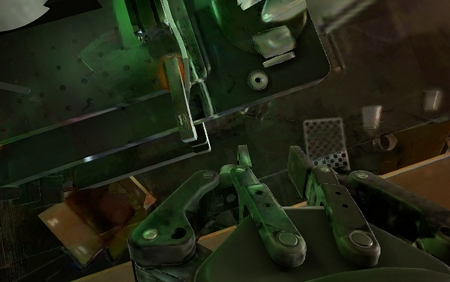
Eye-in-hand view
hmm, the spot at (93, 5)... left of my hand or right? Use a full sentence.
The lateral correction needed for the spot at (93, 5) is to the left.
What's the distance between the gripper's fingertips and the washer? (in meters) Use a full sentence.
From the end effector fingertips to the washer it is 0.13 m.
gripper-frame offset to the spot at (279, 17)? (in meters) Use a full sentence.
In gripper coordinates, the offset from the fingertips to the spot at (279, 17) is 0.04 m right, 0.11 m up and 0.16 m forward.
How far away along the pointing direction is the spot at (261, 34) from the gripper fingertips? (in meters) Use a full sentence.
Along the gripper's pointing direction, the spot at (261, 34) lies ahead of the fingertips by 0.14 m.
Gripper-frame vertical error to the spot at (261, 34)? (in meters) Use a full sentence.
For the arm to point straight at the spot at (261, 34), its up/down shift in the gripper's own frame is 0.09 m up.
